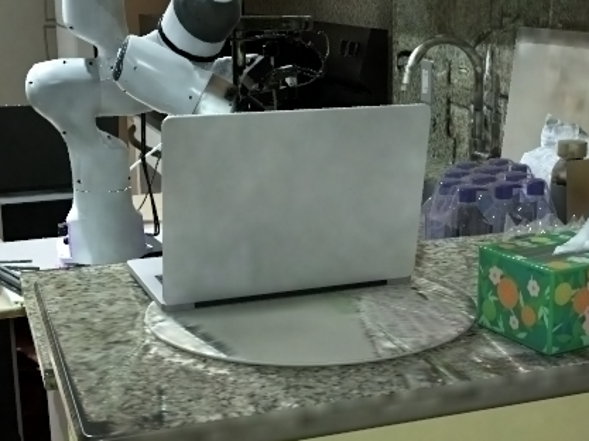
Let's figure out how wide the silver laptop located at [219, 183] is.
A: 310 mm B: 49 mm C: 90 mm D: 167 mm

A

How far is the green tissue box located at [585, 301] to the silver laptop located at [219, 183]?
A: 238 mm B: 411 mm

B

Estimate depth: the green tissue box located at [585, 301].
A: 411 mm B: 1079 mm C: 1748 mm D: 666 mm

B

